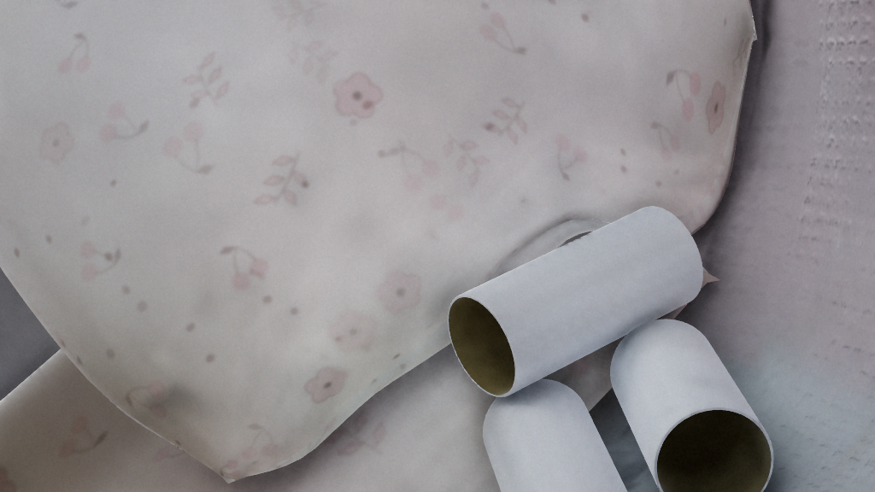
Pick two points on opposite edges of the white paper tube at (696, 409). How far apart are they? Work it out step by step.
Real size ≈ 4.3 cm
Endpoints: (635, 438), (739, 390)
Size in pixels = √((739 − 635)² + (438 − 390)²) = 115 px
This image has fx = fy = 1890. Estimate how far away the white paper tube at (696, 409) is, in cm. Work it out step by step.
Depth = focal length × real size ÷ size in pixels = 1890 × 4.3 ÷ 115 = 70.7 cm
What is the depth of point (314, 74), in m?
0.775
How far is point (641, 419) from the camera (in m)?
0.706
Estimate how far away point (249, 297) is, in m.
0.749
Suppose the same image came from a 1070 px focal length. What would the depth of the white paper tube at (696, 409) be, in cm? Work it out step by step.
Depth = focal length × real size ÷ size in pixels = 1070 × 4.3 ÷ 115 = 40.0 cm
